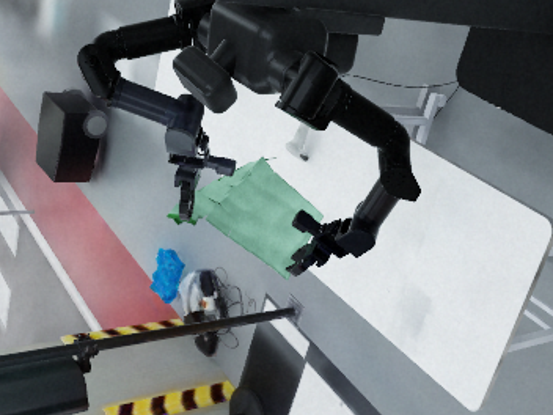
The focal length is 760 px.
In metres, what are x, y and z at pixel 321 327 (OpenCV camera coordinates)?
(0.226, 0.606, 3.816)

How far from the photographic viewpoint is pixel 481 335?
81.24 inches

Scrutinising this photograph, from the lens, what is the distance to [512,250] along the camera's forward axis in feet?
6.453

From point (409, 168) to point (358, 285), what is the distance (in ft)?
2.608

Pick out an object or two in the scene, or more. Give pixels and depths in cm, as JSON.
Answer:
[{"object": "light grey barcode scanner", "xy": [300, 132], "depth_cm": 256.7}]

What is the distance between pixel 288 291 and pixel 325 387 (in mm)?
541

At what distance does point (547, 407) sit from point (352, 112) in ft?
5.544

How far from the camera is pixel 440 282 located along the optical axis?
7.128ft

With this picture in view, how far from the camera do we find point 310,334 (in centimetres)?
389.1

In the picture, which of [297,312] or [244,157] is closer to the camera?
[244,157]

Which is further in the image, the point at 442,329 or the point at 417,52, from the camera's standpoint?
the point at 417,52

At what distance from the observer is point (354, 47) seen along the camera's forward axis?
1838 millimetres

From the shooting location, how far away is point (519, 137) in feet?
9.228

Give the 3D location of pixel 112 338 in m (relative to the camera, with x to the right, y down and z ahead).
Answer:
(-0.724, 0.579, 3.364)

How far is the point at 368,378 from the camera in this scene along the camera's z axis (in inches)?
139.74

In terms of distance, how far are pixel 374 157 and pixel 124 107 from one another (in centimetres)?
84.3

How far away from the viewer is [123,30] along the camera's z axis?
1869 mm

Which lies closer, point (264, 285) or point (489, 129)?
point (489, 129)
